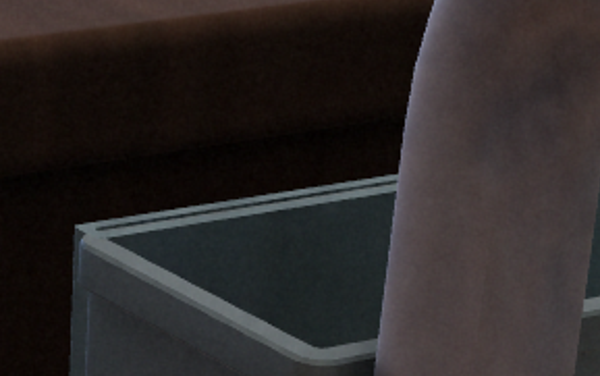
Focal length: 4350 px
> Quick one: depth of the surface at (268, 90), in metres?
The camera is 0.785 m from the surface at (268, 90).
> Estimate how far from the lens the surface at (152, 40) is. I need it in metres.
The surface at (152, 40) sits about 0.764 m away.
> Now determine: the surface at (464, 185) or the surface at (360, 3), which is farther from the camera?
It would be the surface at (360, 3).
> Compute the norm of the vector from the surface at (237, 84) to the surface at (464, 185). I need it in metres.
My estimate is 0.241 m.
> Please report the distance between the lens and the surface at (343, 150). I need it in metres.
0.822 m, roughly.
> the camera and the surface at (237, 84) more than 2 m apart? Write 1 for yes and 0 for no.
0
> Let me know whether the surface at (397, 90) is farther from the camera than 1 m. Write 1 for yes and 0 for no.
0
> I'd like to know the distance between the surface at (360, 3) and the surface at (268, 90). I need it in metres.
My estimate is 0.025 m.
